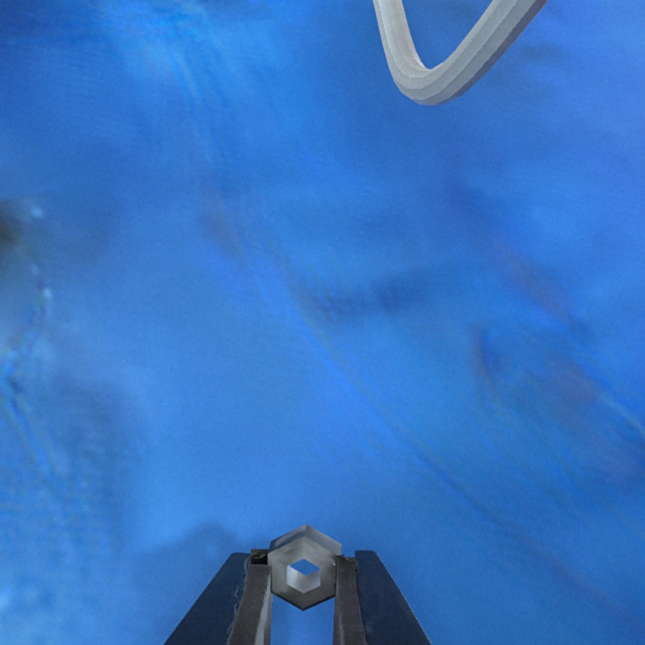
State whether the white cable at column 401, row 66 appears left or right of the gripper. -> Right
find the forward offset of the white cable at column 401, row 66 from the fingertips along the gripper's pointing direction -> 40 millimeters
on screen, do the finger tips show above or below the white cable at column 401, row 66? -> Below
